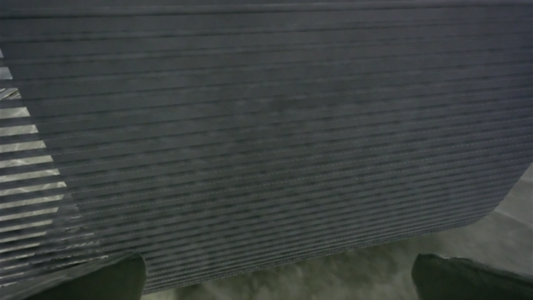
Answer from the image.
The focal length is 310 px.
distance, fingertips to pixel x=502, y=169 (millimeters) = 121
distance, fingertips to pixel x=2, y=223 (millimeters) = 93
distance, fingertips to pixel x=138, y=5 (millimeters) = 78
